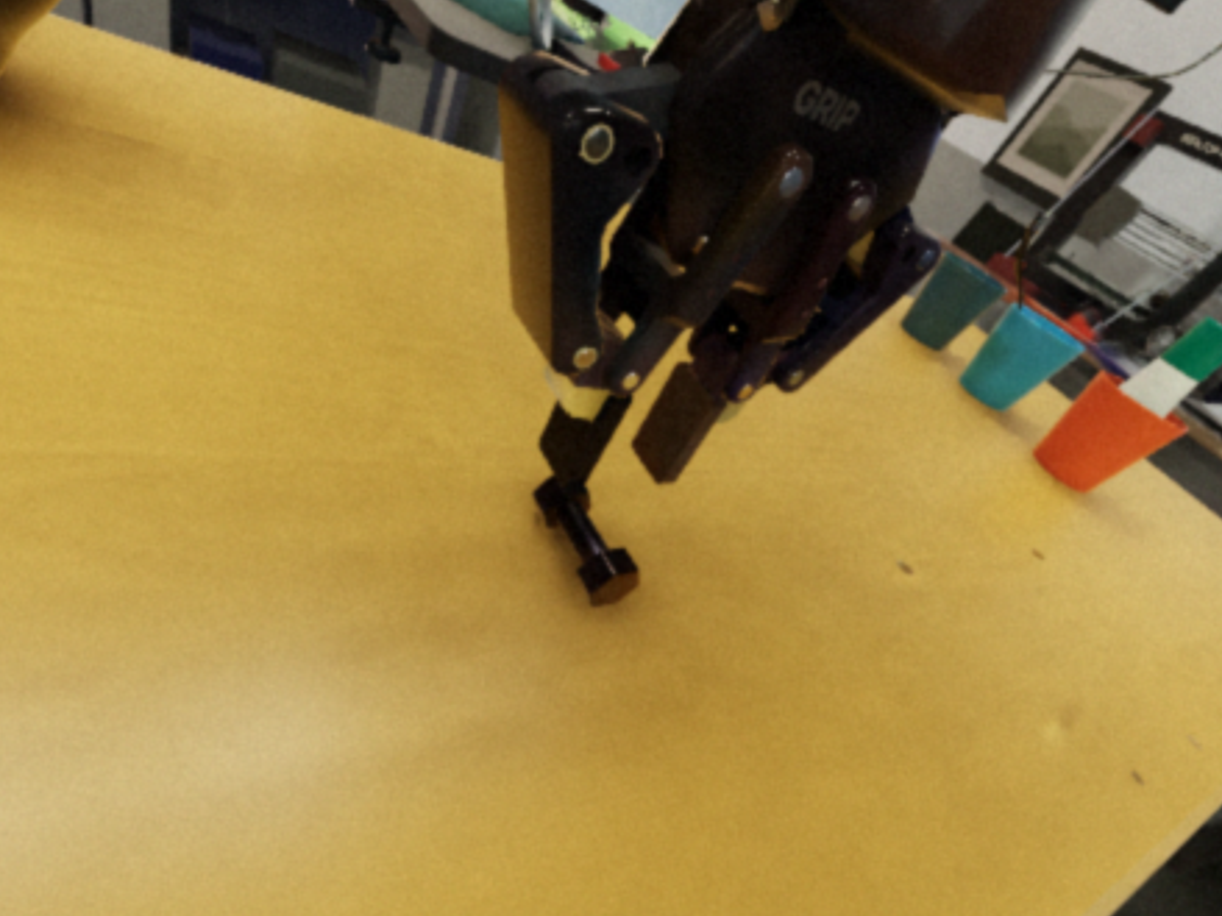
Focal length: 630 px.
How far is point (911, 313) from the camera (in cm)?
70.2
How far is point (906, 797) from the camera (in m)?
0.220
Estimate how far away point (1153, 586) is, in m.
0.476
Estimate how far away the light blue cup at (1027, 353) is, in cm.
64.9
